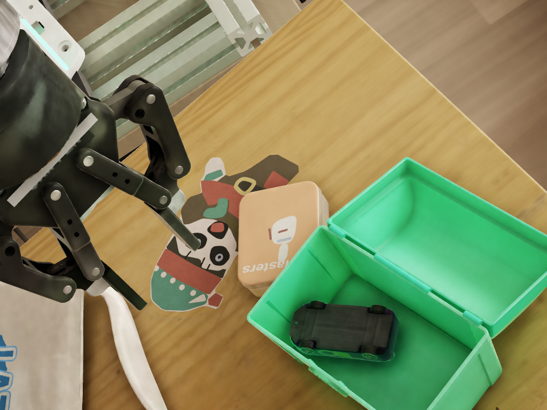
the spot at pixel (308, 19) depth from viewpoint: 99.1 cm.
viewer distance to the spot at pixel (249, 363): 87.0 cm.
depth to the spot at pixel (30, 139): 65.3 cm.
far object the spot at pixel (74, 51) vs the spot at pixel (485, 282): The spot at pixel (74, 51).
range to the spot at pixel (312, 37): 98.1 cm.
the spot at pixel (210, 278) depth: 91.4 cm.
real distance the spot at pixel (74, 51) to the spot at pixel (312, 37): 38.4 cm.
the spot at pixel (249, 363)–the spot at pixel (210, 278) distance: 7.5 cm.
